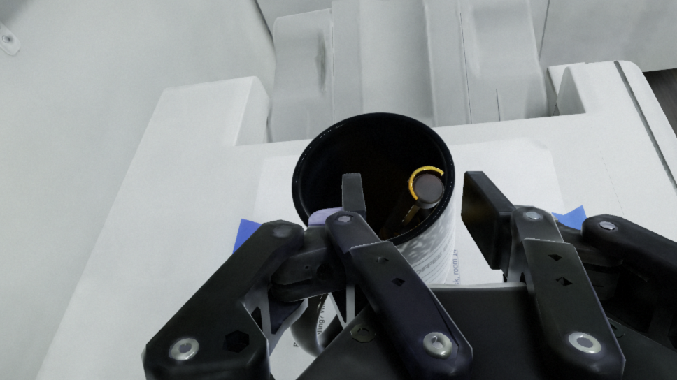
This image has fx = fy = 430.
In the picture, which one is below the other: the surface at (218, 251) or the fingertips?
The surface at (218, 251)
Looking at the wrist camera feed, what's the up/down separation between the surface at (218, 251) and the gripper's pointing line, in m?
Down by 0.151m
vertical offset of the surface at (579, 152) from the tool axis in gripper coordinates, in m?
Down by 0.050m
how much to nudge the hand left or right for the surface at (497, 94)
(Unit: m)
Right by 0.168m
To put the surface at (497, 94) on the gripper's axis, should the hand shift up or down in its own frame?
Down
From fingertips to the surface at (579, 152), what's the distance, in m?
0.277m
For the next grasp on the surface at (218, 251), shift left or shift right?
Left
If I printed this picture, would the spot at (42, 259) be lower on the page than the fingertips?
Yes
